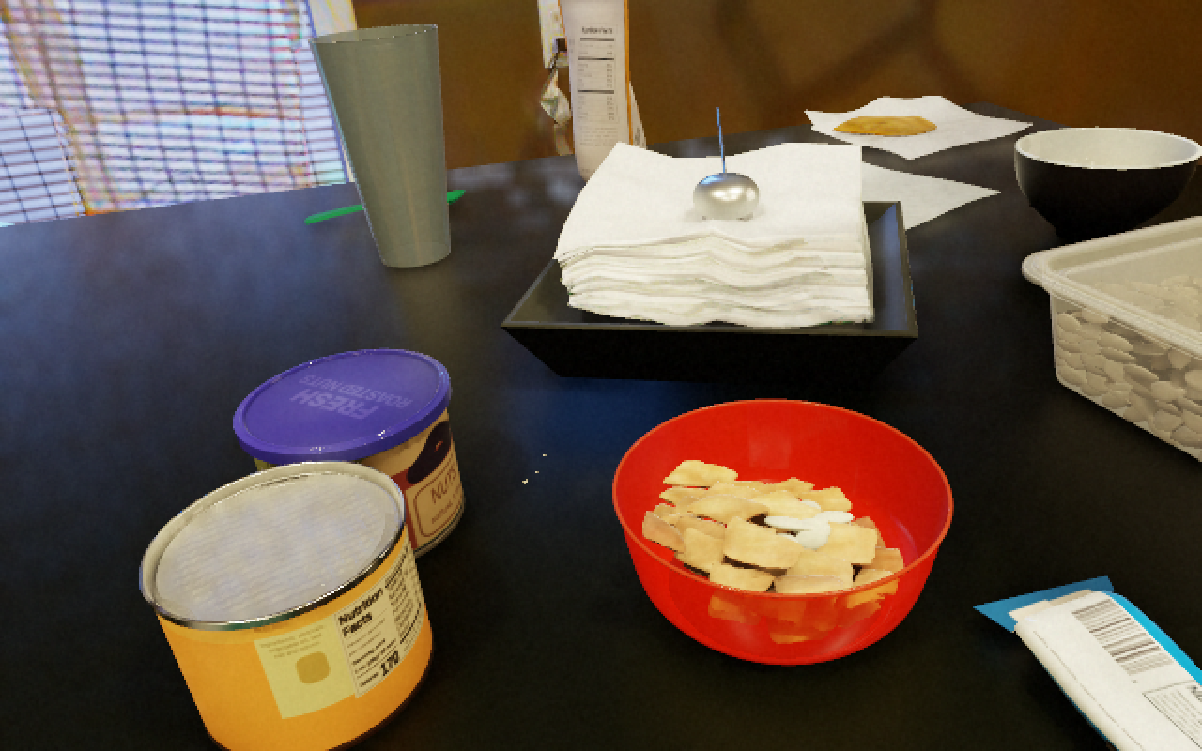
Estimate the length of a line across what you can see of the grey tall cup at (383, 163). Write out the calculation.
Physical span ≈ 18.7 cm
Edge pixels: (371, 28), (393, 266)
Span in pixels = sqrt((393 - 371)^2 + (266 - 28)^2) = 239 px
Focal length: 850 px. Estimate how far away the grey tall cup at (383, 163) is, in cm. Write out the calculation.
Depth = focal length * physical span / span in pixels = 850 * 18.7 / 239 = 66.5 cm
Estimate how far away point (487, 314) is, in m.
0.587
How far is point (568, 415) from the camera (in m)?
0.456
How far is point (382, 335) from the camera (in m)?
0.570
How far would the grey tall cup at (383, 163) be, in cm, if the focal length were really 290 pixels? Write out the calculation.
Depth = focal length * physical span / span in pixels = 290 * 18.7 / 239 = 22.7 cm
